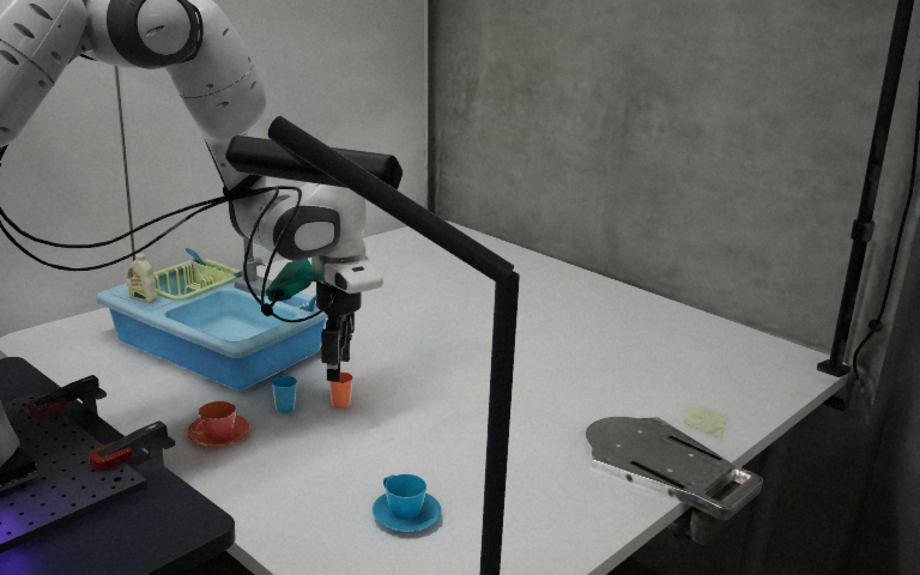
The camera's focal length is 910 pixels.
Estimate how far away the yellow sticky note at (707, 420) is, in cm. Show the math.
Physical span ≈ 6.9 cm
Edge pixels: (685, 414), (724, 426)
Span in the image = √((724 - 685)² + (426 - 414)²) = 41 px
Distance = focal length × physical span / span in the image = 910 × 6.9 / 41 = 153.1 cm
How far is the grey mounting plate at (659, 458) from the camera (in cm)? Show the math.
Physical span ≈ 27.6 cm
Edge pixels: (585, 430), (736, 518)
Span in the image = √((736 - 585)² + (518 - 430)²) = 175 px
Distance = focal length × physical span / span in the image = 910 × 27.6 / 175 = 143.5 cm
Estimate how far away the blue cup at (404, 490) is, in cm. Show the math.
Physical span ≈ 6.6 cm
Edge pixels: (404, 474), (404, 519)
Span in the image = 519 - 474 = 45 px
Distance = focal length × physical span / span in the image = 910 × 6.6 / 45 = 133.5 cm
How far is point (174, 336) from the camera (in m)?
1.645
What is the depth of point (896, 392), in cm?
190.7
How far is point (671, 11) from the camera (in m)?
1.931
